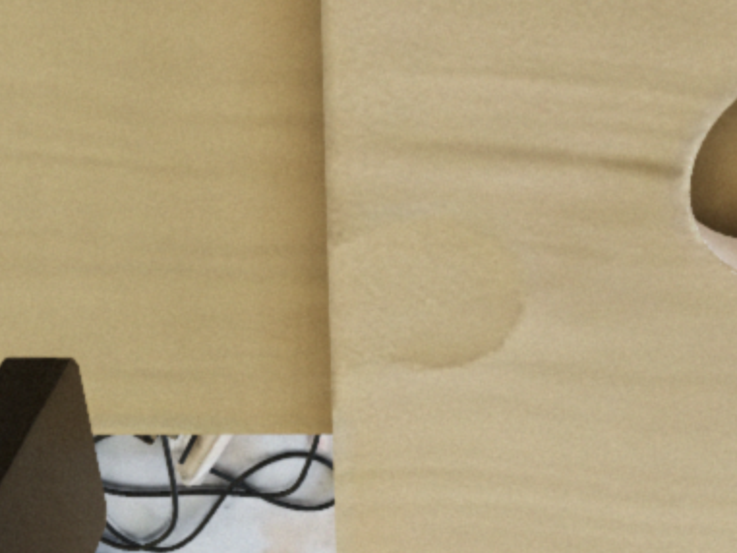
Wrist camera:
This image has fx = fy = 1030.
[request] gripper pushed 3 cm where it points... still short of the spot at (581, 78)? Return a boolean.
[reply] True
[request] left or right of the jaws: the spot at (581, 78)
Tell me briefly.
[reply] Right, no doubt.
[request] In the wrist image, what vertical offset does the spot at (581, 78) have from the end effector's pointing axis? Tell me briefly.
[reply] A correction of 2.0 cm up.
